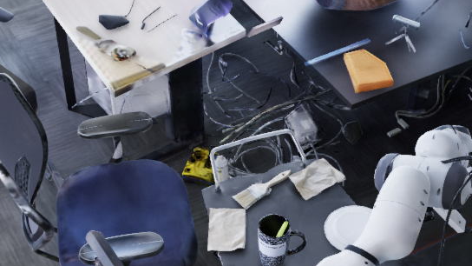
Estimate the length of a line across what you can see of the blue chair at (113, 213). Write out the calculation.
True size: about 56.9 cm
Edge pixels: (26, 238), (187, 193)
Size in pixels = sqrt((187 - 26)^2 + (238 - 193)^2) = 167 px
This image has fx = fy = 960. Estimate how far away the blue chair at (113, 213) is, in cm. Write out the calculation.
Distance from the camera = focal length * true size / size in pixels = 960 * 56.9 / 167 = 327.1 cm
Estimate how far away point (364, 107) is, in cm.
418.9
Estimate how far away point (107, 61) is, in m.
3.271
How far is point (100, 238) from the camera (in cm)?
224.0
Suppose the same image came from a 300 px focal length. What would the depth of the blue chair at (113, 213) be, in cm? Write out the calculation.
Distance from the camera = focal length * true size / size in pixels = 300 * 56.9 / 167 = 102.2 cm
